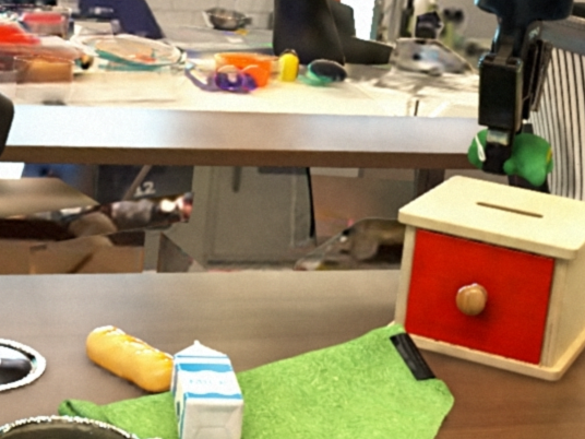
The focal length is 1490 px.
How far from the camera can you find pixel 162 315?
1228mm

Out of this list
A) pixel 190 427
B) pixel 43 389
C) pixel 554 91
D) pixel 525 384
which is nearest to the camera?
pixel 190 427

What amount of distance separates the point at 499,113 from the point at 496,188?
7.13 inches

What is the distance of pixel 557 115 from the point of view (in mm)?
1791

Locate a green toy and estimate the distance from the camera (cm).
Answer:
[534,162], 115.2 cm

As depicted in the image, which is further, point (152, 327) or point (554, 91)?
point (554, 91)

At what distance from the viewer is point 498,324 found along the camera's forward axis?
1.183 meters

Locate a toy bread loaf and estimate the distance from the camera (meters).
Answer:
(152, 366), 1.071 meters

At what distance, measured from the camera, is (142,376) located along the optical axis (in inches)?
42.22

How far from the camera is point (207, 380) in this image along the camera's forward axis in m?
0.990

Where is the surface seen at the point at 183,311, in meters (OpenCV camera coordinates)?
(-0.090, 0.076, 1.241)

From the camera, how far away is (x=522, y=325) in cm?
117.5

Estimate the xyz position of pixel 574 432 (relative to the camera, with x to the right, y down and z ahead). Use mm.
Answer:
(204, 154, 1082)

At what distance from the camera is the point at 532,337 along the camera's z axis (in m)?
1.173

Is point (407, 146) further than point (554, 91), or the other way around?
point (554, 91)

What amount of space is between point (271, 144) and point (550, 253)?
27.7cm

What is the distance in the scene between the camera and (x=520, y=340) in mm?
1178

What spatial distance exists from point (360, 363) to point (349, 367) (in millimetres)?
12

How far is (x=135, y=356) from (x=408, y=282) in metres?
0.249

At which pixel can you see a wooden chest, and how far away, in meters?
[542, 222], 1.204 meters
